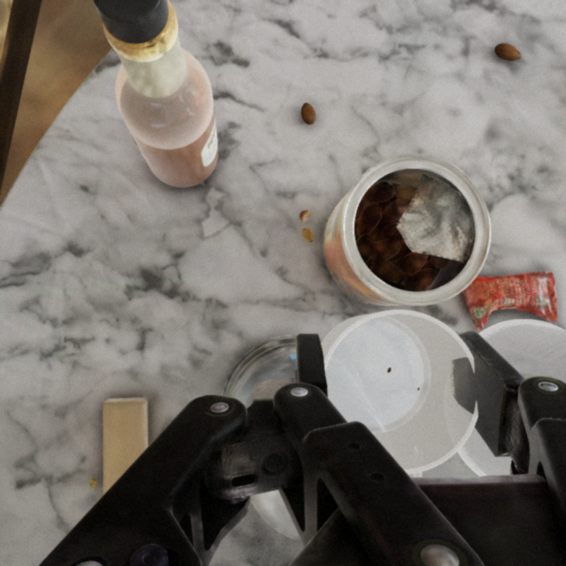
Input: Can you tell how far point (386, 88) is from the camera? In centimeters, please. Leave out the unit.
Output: 36.0
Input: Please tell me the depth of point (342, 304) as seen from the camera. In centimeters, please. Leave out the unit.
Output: 34.9
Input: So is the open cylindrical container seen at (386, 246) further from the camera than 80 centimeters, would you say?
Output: No
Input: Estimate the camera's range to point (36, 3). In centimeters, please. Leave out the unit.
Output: 44.9
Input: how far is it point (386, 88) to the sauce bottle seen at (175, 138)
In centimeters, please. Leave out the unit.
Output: 17.7
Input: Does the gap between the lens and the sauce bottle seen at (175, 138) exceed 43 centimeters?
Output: No
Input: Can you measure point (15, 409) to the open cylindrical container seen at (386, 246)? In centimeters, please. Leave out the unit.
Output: 25.3
